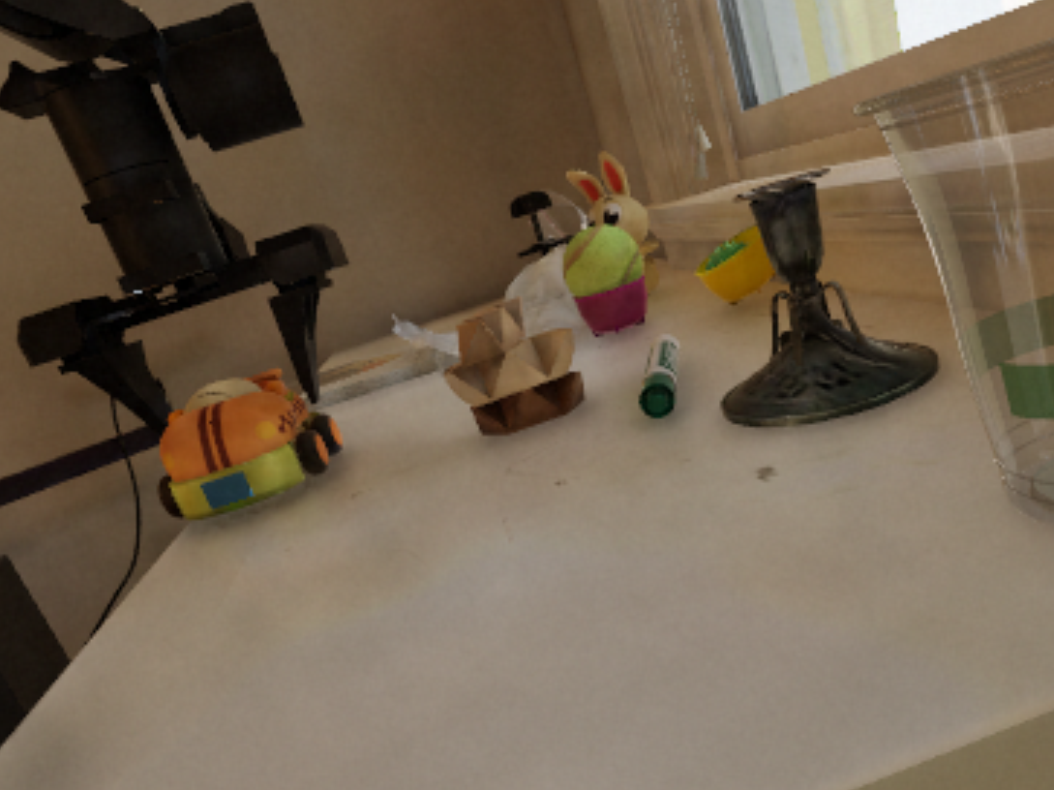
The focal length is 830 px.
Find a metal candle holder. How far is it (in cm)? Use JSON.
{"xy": [837, 361], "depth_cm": 34.3}
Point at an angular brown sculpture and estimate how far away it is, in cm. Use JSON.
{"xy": [486, 416], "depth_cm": 45.5}
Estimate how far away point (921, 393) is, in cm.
32.6
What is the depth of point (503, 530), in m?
0.33
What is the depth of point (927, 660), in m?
0.18
